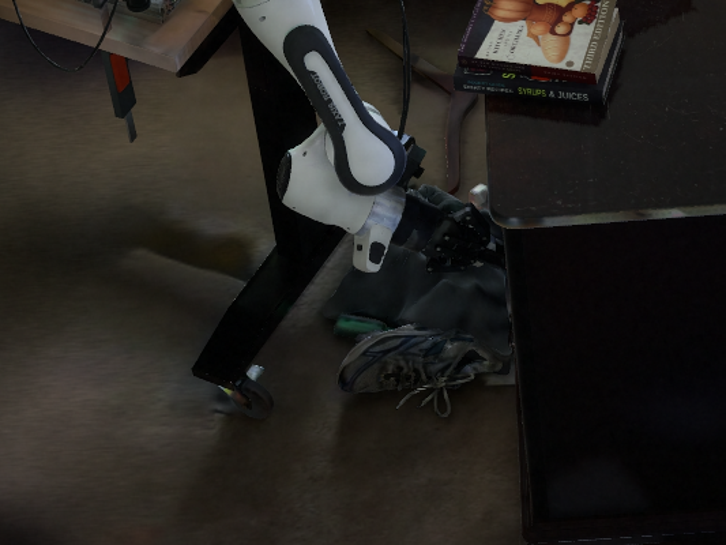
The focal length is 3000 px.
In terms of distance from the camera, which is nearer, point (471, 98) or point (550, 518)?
point (550, 518)

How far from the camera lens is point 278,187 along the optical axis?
13.948 feet

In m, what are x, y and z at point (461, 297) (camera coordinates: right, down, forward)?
(0.159, 0.041, 4.881)

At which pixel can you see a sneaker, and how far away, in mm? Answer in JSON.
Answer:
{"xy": [398, 361], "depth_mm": 4865}

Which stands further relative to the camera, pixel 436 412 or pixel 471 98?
pixel 471 98

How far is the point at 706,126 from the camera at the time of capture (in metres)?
4.143

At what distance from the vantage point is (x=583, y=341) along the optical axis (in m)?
4.265

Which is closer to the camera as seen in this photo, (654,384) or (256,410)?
(654,384)

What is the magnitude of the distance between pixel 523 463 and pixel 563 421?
0.269 m

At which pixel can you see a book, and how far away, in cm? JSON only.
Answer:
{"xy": [571, 90], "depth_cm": 418.8}

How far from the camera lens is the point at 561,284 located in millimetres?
4182

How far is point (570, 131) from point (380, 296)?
36.21 inches

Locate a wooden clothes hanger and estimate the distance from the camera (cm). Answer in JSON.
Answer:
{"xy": [455, 117], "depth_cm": 535.1}

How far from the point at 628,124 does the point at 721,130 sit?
12.8cm

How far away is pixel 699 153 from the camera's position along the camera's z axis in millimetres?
4107

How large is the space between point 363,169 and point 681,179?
43.6 centimetres

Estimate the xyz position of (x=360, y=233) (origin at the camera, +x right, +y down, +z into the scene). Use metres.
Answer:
(-0.004, -0.055, 4.273)

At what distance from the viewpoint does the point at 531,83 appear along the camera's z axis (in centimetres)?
420.1

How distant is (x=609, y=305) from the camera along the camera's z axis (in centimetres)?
421.3

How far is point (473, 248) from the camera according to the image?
4.360 meters
